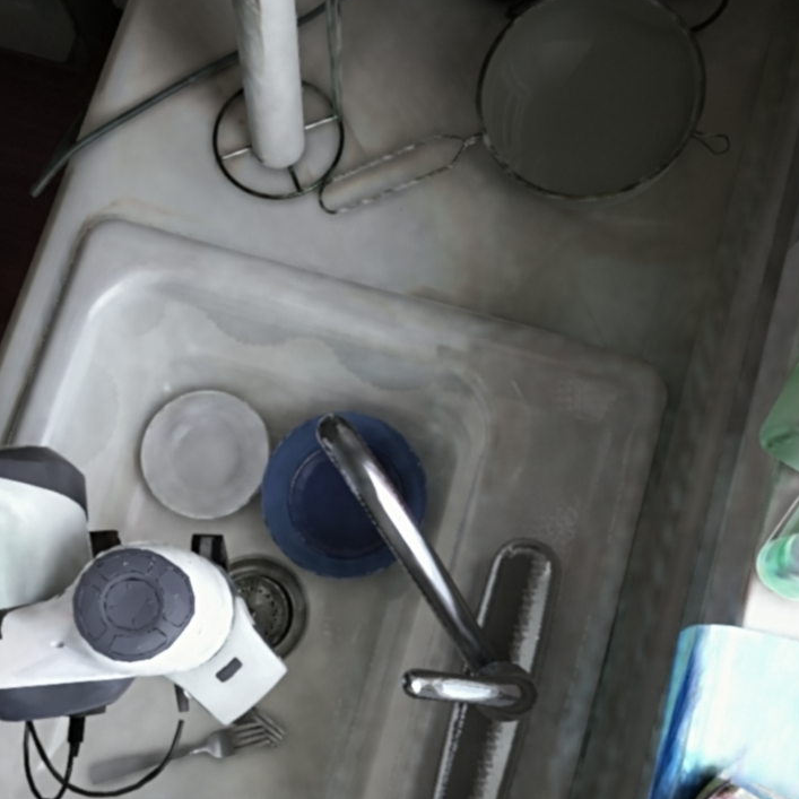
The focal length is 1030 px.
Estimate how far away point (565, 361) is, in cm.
90.6
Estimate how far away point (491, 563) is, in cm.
88.6
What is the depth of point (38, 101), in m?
1.997
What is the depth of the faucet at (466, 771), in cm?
84.0
